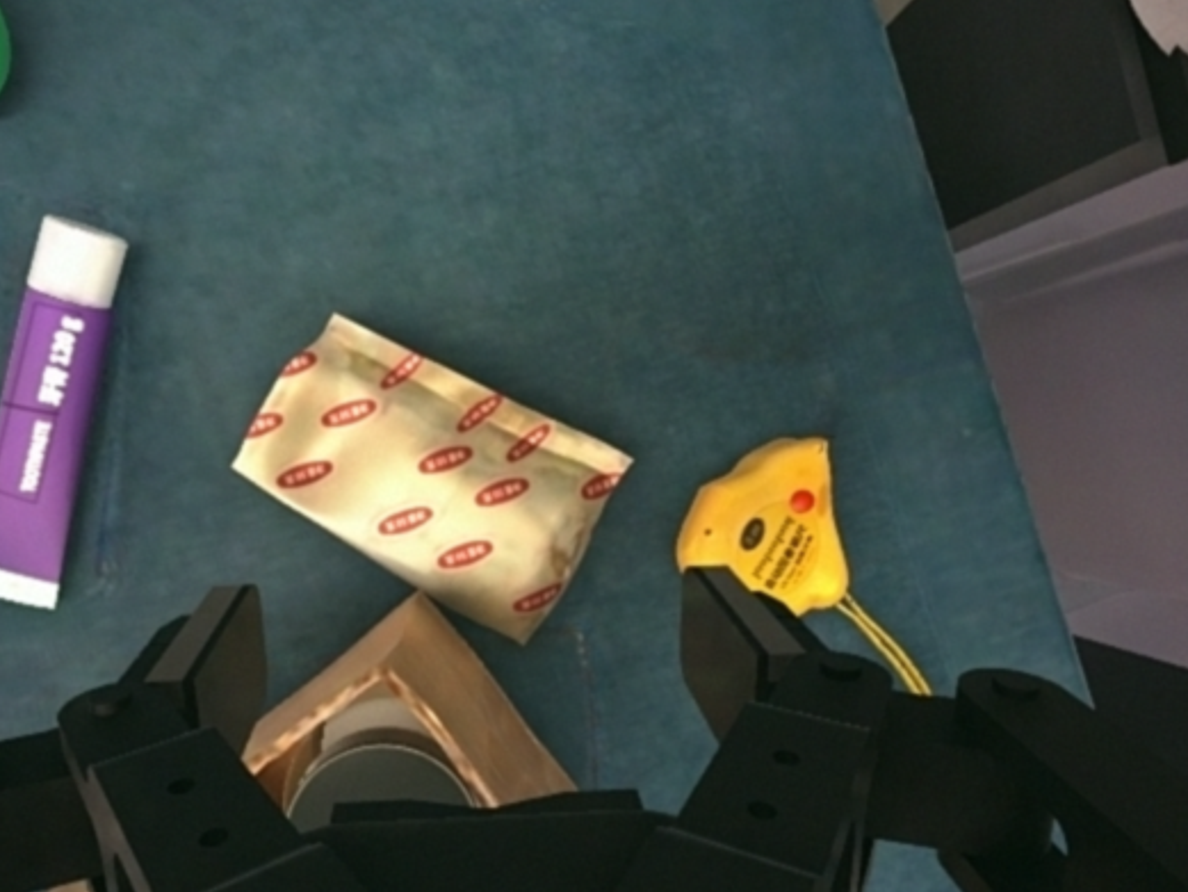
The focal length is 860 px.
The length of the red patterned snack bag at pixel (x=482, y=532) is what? ~148mm
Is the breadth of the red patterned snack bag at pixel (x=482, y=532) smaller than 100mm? yep
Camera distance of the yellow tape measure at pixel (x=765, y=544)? ~360mm
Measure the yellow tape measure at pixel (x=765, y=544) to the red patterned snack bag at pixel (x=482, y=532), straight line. ~119mm
